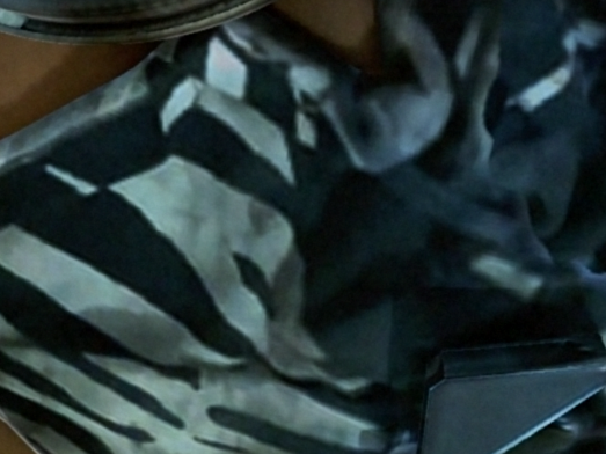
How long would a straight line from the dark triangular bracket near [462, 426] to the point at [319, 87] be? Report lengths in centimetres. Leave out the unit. 10.3
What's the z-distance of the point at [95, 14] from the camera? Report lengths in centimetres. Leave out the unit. 13.8
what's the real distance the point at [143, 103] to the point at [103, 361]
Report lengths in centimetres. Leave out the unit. 8.3
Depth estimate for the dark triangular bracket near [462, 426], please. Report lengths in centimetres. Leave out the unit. 20.0
